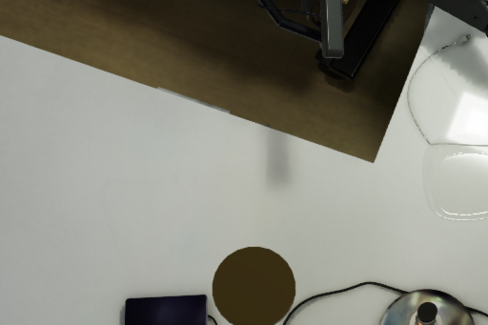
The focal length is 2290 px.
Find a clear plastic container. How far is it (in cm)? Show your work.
Pixel: (457, 177)
Endpoints: (468, 132), (468, 221)
Apparent size = 221 - 132 = 89 px
Real size ≈ 16.8 cm
Depth = focal length · real size / apparent size = 2290 · 16.8 / 89 = 432.3 cm
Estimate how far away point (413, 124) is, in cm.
434.4
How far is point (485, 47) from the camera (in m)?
4.378
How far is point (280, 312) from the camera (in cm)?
297.9
